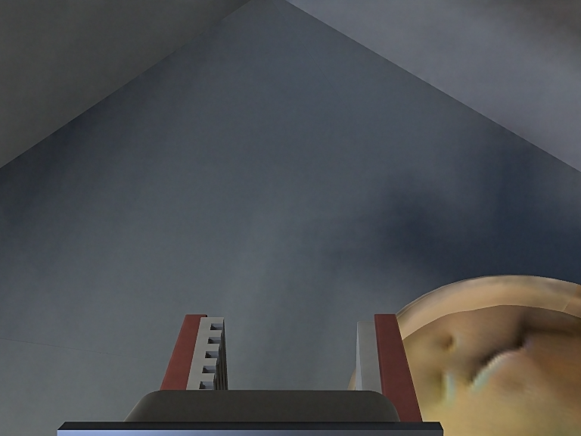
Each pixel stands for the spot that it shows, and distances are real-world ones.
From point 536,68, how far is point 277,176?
0.434 feet

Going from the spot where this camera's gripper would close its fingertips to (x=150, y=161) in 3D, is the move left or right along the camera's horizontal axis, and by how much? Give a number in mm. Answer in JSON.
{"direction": "left", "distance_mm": 57}

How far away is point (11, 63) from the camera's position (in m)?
0.312

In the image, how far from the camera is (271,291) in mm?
332

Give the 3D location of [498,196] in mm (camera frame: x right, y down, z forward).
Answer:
(93, -10, 397)

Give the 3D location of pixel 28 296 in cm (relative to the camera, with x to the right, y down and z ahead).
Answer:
(-8.9, 2.7, 30.7)

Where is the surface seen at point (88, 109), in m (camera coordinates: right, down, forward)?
(-0.084, -0.045, 0.375)

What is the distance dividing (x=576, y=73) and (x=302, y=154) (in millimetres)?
128

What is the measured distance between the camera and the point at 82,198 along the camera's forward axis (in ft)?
1.120

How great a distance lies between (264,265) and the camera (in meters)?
0.340

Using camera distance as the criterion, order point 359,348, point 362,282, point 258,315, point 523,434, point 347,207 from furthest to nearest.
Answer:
point 347,207 → point 362,282 → point 258,315 → point 523,434 → point 359,348

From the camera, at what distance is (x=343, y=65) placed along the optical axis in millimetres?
435

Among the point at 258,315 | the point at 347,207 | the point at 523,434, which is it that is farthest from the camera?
the point at 347,207

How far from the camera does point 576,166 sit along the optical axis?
1.383 feet

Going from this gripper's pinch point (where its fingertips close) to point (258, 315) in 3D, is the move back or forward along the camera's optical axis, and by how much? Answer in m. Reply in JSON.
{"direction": "forward", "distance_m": 0.162}

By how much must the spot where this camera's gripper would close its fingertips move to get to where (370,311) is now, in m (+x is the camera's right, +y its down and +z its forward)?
(0.030, 0.009, 0.175)

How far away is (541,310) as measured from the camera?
29.1 cm

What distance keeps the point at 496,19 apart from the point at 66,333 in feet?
0.771

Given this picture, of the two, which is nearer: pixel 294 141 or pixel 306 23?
pixel 294 141

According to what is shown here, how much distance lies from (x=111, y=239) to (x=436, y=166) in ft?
0.499

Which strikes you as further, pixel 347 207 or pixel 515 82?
pixel 515 82

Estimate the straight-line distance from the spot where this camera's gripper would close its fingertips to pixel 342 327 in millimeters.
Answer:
168

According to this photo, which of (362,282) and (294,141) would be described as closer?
(362,282)

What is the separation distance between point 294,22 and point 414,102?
2.96 inches

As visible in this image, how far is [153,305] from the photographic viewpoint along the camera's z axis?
0.316 meters

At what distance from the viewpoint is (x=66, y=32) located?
1.084 ft

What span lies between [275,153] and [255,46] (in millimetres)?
73
